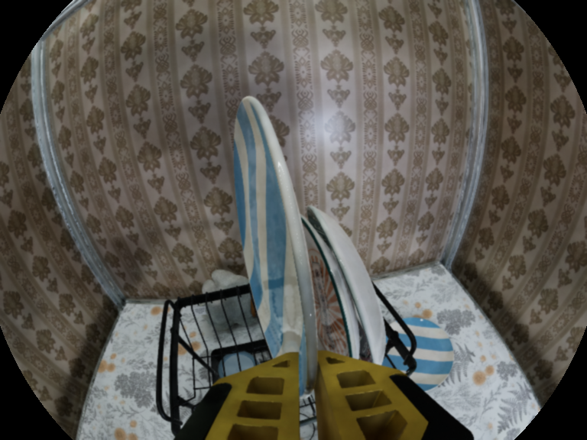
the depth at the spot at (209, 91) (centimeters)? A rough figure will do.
35 cm
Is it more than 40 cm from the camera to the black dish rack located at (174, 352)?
no
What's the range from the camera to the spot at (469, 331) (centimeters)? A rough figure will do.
37 cm
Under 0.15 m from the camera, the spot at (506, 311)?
no
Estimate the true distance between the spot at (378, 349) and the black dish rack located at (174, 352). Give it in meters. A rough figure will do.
0.23 m
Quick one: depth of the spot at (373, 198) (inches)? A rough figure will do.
20 in
